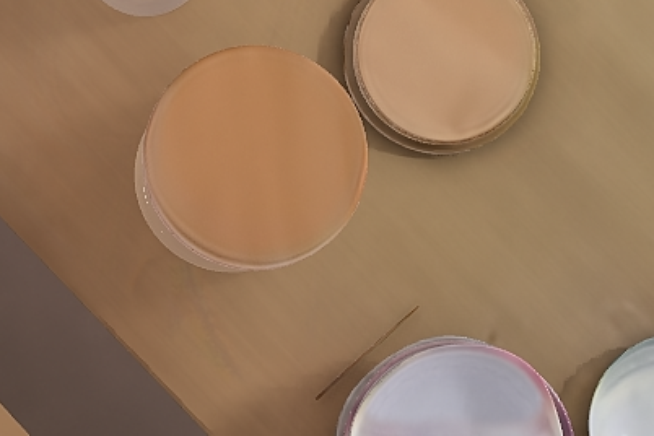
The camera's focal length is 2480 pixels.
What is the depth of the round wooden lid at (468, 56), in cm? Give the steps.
Real size: about 10.0 cm
Endpoints: (343, 56), (539, 56)
Size in the image = 539 - 343 = 196 px
Distance = focal length * real size / size in the image = 2480 * 10.0 / 196 = 126.5 cm
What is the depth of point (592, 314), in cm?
127.0
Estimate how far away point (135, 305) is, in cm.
126.3
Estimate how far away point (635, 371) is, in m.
1.258
